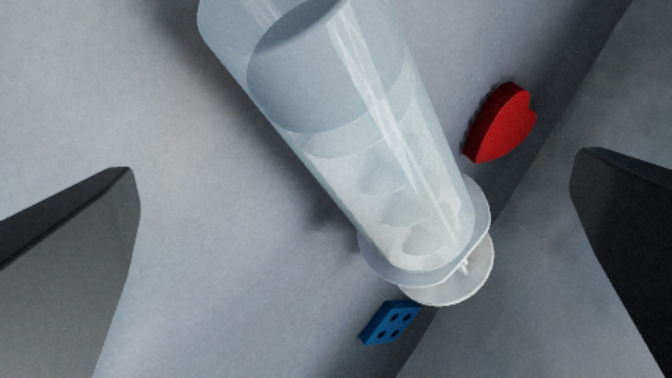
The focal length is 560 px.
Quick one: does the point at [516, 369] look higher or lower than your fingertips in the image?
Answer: lower
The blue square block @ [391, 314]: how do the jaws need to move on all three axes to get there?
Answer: right 5.7cm, down 27.8cm and forward 26.2cm
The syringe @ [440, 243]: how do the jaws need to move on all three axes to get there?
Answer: right 6.1cm, down 12.6cm and forward 15.3cm
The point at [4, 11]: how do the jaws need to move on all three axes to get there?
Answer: left 11.0cm, up 1.2cm and forward 10.2cm
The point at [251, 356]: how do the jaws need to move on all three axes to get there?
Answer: left 5.6cm, down 25.7cm and forward 20.2cm
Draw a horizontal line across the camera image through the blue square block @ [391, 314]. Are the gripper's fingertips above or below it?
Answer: above
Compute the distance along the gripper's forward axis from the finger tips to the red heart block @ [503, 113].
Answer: 25.0cm
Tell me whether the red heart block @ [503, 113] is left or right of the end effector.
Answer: right
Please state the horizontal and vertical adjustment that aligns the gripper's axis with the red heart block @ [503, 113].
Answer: right 12.2cm and down 9.1cm
